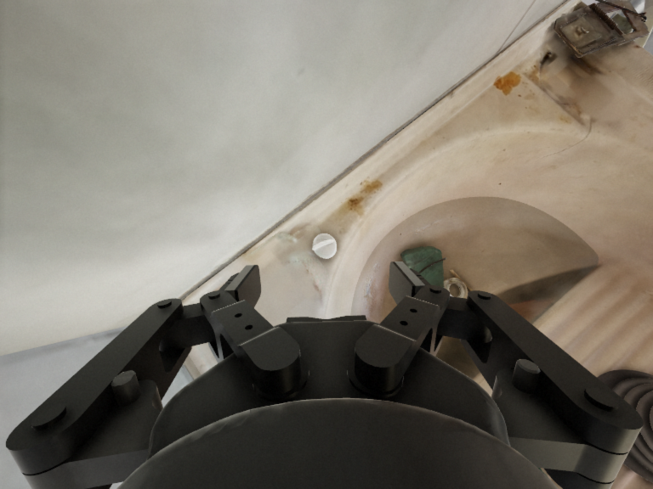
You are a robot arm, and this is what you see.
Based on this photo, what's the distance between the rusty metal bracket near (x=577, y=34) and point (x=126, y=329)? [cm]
46.9 cm
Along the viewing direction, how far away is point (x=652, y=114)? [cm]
25.0 cm
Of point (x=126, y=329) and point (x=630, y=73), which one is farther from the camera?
Point (x=630, y=73)
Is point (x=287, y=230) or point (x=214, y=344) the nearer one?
Point (x=214, y=344)
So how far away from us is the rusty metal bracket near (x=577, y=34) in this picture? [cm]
24.9 cm
